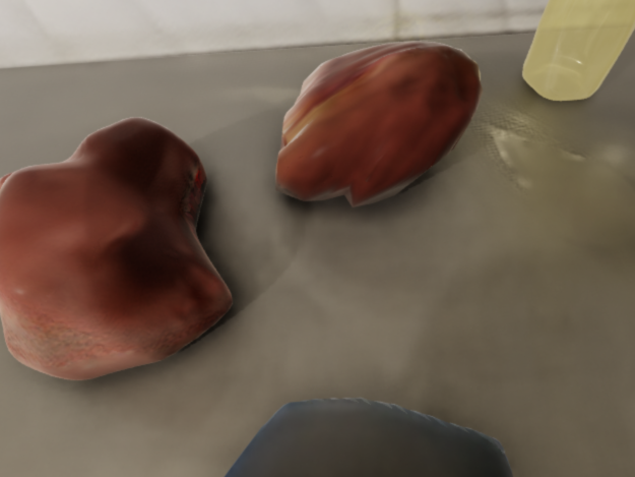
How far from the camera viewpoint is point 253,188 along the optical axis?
0.208m

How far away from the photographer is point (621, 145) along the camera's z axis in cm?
19.7

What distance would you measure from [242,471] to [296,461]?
13mm

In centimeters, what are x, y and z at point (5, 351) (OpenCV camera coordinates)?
(-13.0, 4.9, 17.2)

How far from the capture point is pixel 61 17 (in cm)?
29.0

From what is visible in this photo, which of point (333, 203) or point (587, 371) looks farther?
point (333, 203)

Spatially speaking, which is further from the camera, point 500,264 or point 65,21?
point 65,21

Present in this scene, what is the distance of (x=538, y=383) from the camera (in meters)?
0.135

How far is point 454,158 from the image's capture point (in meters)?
0.205

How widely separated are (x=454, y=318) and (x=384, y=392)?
4.4 centimetres

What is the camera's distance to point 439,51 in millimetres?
163

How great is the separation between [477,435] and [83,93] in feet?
0.975

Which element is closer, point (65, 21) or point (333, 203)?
point (333, 203)

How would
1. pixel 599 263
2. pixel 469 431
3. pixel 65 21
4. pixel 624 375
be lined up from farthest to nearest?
pixel 65 21 > pixel 599 263 > pixel 624 375 > pixel 469 431

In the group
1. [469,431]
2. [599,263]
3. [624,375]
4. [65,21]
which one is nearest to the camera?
[469,431]

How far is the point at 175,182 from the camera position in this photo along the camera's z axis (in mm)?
178

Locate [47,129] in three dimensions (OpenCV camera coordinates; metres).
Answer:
(-0.158, -0.063, 0.251)

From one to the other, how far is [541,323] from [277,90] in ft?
0.679

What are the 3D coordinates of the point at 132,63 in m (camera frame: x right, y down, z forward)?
(-0.122, -0.117, 0.283)

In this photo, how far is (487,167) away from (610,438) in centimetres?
13.9

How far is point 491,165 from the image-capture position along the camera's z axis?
20.0cm

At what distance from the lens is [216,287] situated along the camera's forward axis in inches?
6.10

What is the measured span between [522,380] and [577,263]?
0.066m
